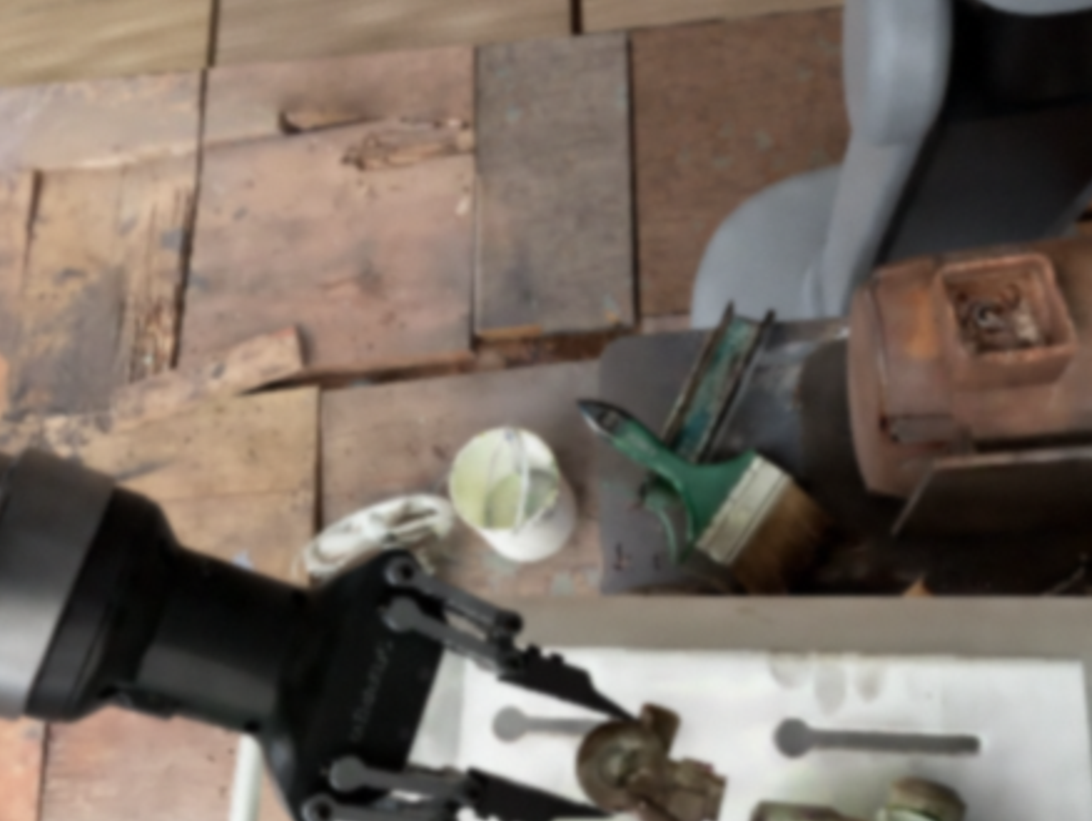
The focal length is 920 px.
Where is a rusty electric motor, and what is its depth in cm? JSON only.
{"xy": [1008, 398], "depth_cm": 60.0}
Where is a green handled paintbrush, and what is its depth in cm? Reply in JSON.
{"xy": [746, 535], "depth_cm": 74.7}
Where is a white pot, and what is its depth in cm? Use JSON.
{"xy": [497, 500], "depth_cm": 160.2}
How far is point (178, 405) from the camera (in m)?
1.765
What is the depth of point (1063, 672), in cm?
36.1
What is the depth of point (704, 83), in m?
1.748
